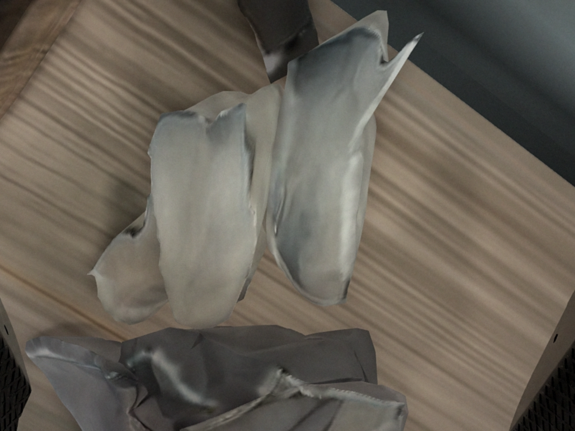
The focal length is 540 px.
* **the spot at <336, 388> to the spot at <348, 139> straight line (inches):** 3
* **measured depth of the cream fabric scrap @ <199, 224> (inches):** 6
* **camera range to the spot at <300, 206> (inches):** 7
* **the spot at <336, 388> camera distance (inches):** 6
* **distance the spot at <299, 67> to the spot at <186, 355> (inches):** 4
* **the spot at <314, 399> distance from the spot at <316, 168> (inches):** 3
